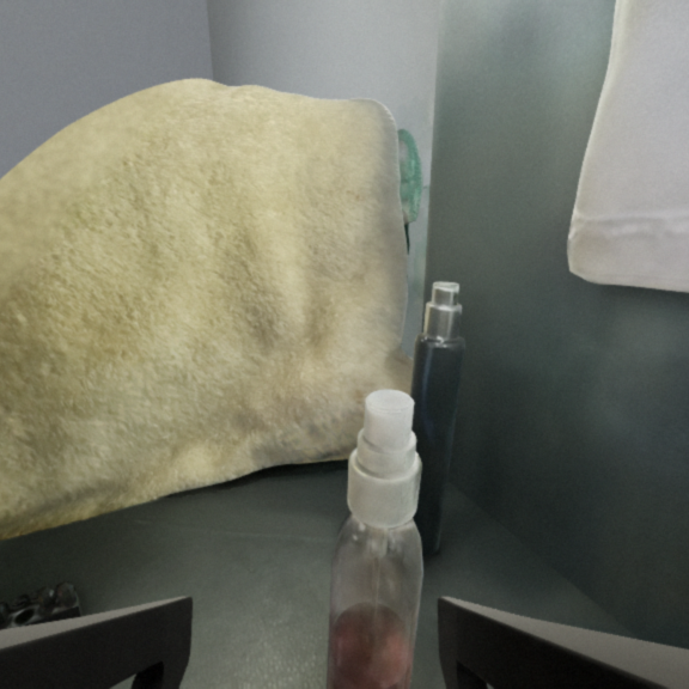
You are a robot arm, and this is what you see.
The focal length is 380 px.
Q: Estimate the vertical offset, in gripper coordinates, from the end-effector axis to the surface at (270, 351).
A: Up: 0.088m.
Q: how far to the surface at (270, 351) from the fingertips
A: 0.211m.
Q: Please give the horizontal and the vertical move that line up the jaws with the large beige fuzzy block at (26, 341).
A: Left: 0.188m / up: 0.088m.
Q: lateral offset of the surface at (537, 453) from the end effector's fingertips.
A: Right: 0.117m.
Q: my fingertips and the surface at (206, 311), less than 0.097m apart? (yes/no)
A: No.
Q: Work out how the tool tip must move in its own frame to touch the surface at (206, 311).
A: Left: 0.091m / up: 0.114m / forward: 0.166m.
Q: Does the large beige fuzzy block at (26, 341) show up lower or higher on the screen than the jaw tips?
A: Higher.
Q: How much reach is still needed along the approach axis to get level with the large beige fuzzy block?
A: 0.131m.
